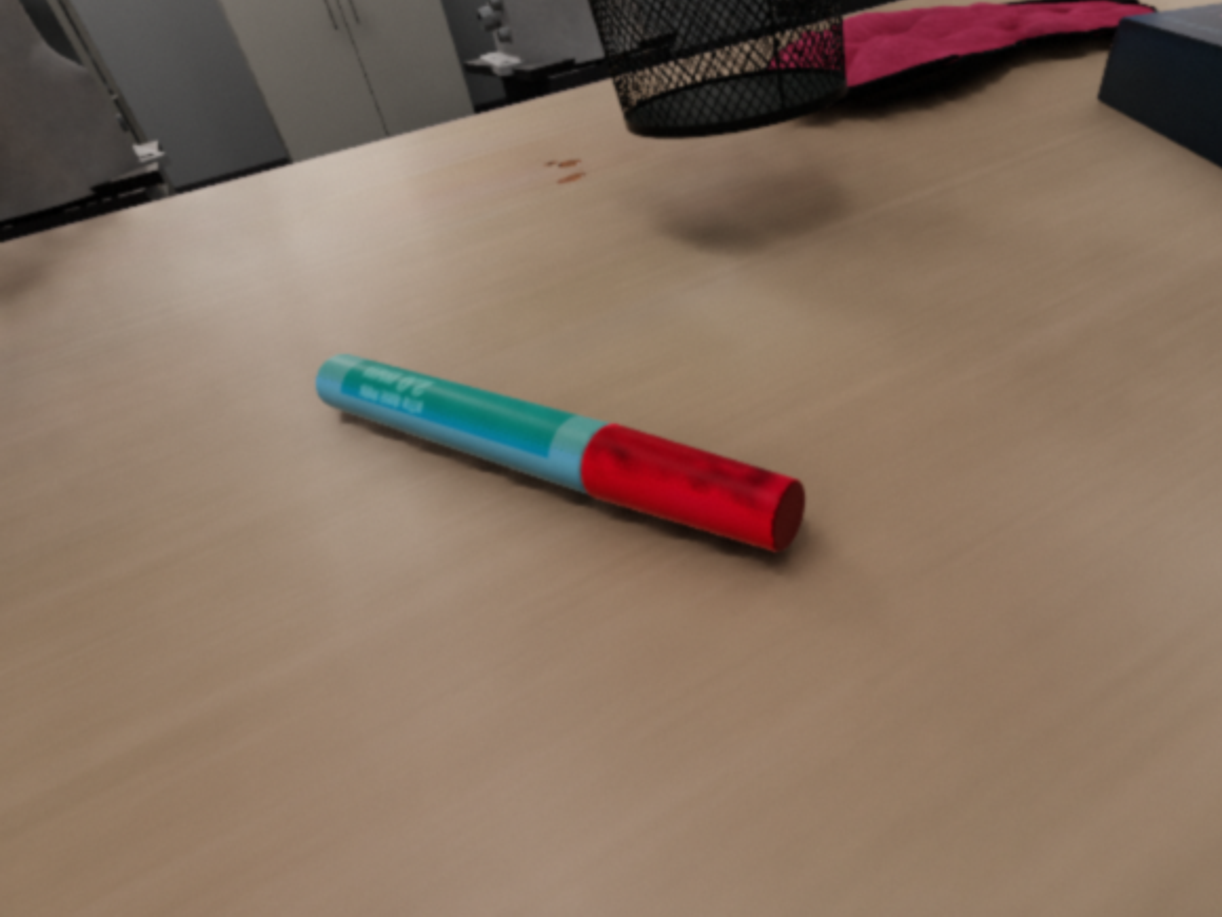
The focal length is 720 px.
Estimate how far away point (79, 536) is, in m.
0.179
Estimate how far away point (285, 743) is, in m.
0.119
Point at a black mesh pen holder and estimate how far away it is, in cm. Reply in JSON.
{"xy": [742, 104], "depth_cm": 25.0}
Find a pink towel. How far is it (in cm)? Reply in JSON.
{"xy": [909, 55], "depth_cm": 39.2}
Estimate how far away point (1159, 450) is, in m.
0.142
